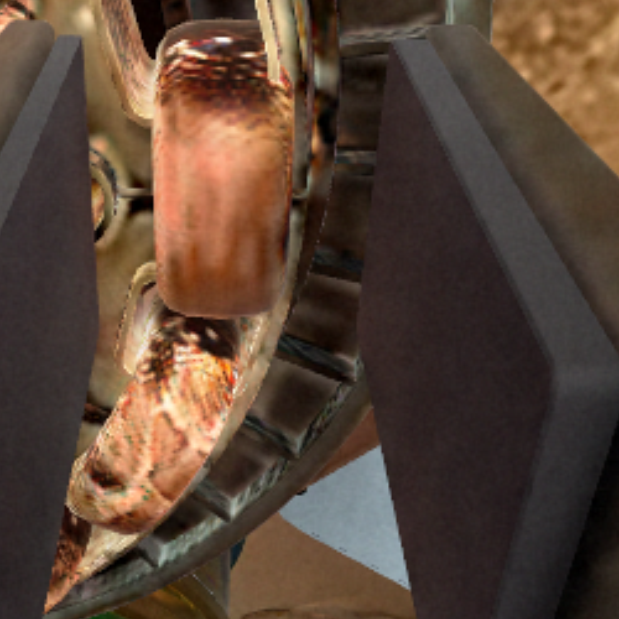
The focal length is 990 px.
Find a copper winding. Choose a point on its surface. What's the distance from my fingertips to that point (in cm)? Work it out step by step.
Where the fingertips would meet: pixel (235, 195), depth ≈ 9.1 cm
Copper winding: pixel (204, 127), depth ≈ 8.9 cm
Forward = object depth - fingertip depth = 8.9 - 9.1 = -0.2 cm
Right of the fingertips ≈ -0.3 cm
Down from the fingertips ≈ -0.6 cm
Total distance = √(forward² + right² + down²) = √((-0.2)² + (-0.3)² + (-0.6)²) = 0.7 cm
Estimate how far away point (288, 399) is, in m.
0.141
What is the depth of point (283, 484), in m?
0.144
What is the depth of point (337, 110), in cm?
11.1
